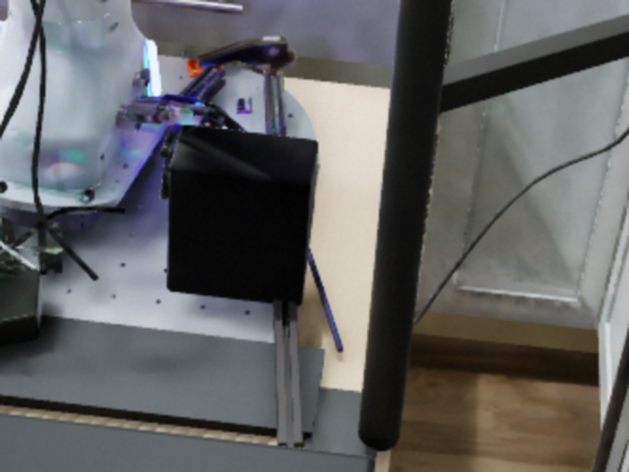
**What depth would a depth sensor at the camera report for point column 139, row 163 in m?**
The camera is 1.48 metres from point column 139, row 163.

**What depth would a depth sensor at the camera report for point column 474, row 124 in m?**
The camera is 2.11 metres from point column 474, row 124.

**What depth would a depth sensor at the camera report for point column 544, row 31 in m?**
The camera is 2.00 metres from point column 544, row 31.

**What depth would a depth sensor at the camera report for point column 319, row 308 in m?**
The camera is 1.42 metres from point column 319, row 308.

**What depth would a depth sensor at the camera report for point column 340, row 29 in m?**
The camera is 1.81 metres from point column 340, row 29.

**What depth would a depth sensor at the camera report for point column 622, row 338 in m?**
The camera is 2.15 metres from point column 622, row 338.

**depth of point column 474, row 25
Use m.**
It's roughly 2.00 metres from the lens.

